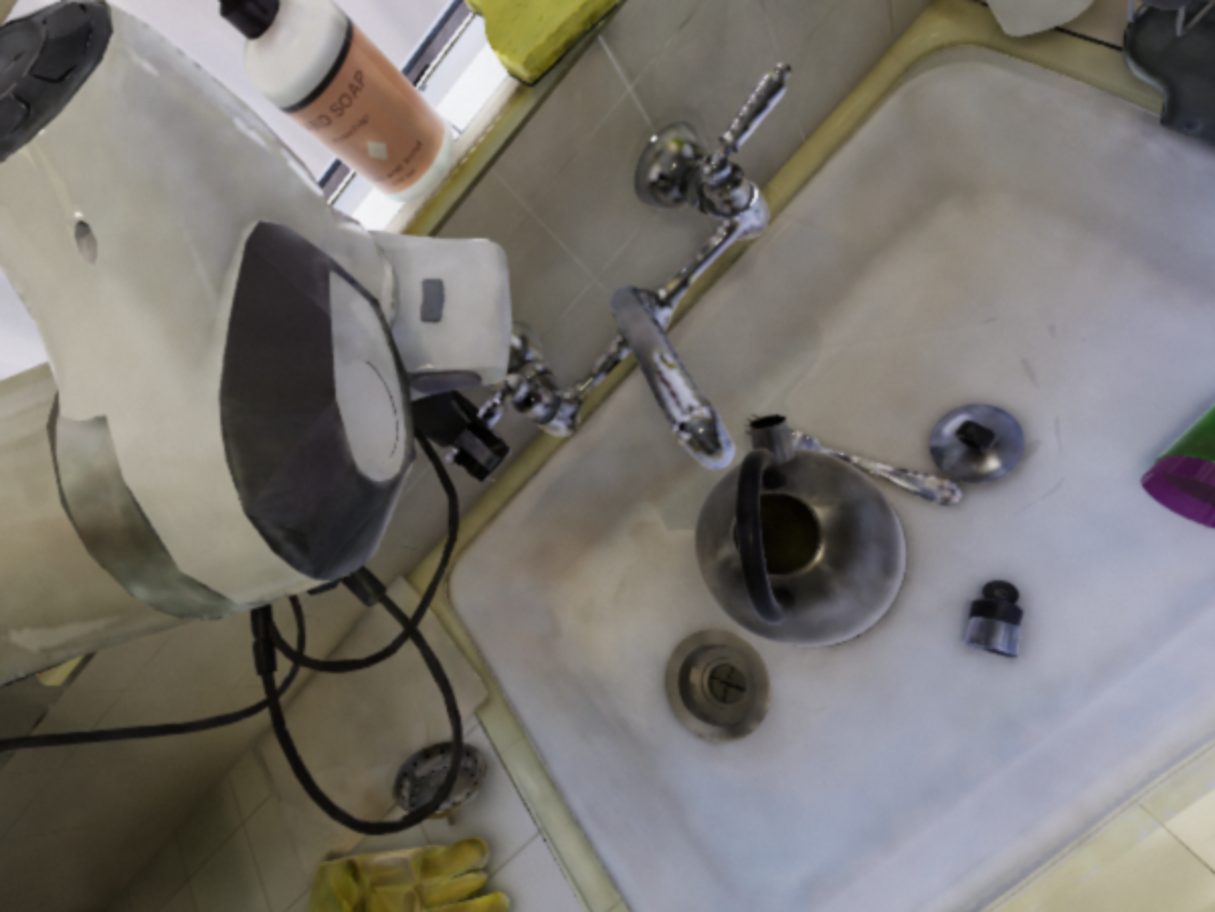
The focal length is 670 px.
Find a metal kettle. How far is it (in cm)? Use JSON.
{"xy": [793, 565], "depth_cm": 70.1}
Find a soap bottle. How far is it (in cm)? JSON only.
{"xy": [403, 128], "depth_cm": 42.1}
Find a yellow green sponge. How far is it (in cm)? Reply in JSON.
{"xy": [538, 13], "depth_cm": 41.9}
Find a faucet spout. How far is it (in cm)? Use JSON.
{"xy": [670, 391], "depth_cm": 40.8}
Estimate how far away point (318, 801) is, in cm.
28.4
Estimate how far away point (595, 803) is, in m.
0.614
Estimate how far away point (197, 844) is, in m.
0.795
